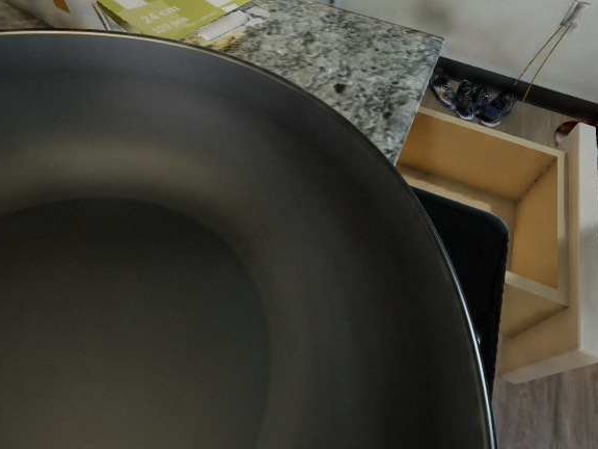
| distance from the dark trainer located at (438, 87) to point (451, 408) (cm) | 188.9 |
| camera depth of point (545, 26) (cm) | 142.1 |
| front-most of point (175, 321), the dark trainer located at (438, 87) | point (175, 321) |
